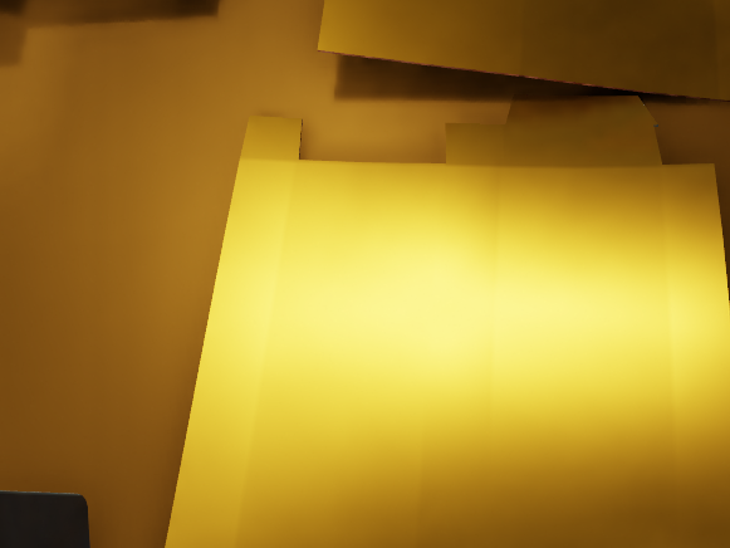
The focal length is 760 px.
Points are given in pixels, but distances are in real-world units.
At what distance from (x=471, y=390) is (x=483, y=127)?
0.161ft

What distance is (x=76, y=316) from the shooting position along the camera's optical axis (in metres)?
0.133

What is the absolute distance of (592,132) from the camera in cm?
13.1

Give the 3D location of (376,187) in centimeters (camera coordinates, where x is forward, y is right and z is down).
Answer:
(13.2, 0.2, -1.5)

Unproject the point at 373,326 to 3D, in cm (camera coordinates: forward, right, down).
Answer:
(12.1, 0.2, 0.8)

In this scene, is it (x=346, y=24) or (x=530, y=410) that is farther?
(x=346, y=24)

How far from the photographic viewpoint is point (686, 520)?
0.329ft

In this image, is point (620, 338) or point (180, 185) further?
point (180, 185)

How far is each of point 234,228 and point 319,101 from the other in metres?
0.030

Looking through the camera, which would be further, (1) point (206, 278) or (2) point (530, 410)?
(1) point (206, 278)

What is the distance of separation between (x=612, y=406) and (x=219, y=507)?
0.196 feet

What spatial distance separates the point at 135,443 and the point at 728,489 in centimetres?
9.0

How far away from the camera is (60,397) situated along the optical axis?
0.419 feet

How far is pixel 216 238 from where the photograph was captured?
0.443 ft

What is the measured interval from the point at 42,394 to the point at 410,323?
0.195 feet

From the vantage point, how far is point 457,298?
0.121 m

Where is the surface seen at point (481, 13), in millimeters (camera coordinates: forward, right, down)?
(139, 22, -48)

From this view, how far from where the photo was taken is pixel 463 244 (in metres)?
0.124

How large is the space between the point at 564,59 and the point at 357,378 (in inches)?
2.71

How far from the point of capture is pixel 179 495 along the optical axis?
0.115m

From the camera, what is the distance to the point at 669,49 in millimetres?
137
